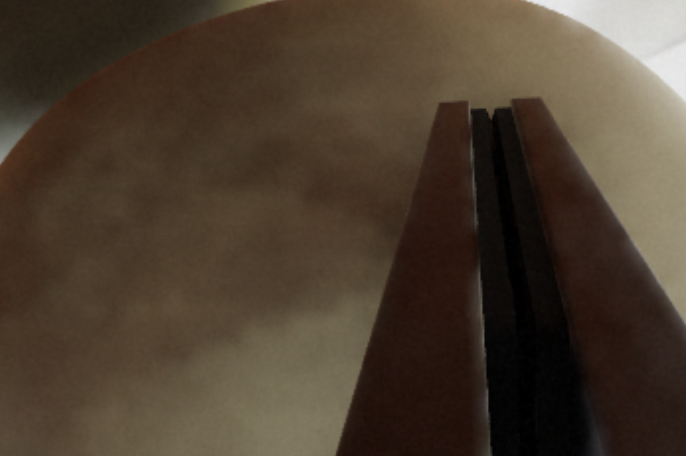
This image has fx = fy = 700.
forward gap from the jaw tips along the gripper's axis to point (x=584, y=109) - 1.2 inches
claw alignment to point (x=584, y=109) - Right 0.7 inches, up 0.1 inches
lateral move to align with point (x=190, y=149) - Left 1.8 inches
jaw tips to point (x=190, y=149) forward along the tool axis - 0.6 inches
